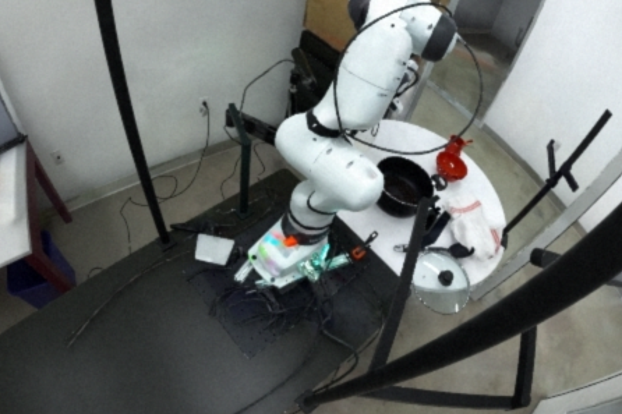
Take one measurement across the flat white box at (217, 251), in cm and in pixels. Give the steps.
True span: about 9.9 cm
Edges: (196, 247), (231, 254)
Apparent span = sqrt((231 - 196)^2 + (254 - 247)^2) = 36 px
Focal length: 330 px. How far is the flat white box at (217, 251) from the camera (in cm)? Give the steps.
Distance from the camera = focal length * true span / apparent span = 330 * 9.9 / 36 = 90.8 cm
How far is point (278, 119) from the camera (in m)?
2.388
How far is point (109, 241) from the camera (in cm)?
183.8
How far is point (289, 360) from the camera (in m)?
0.774
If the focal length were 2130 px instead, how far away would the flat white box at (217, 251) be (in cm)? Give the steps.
Distance from the camera = focal length * true span / apparent span = 2130 * 9.9 / 36 = 585.8 cm
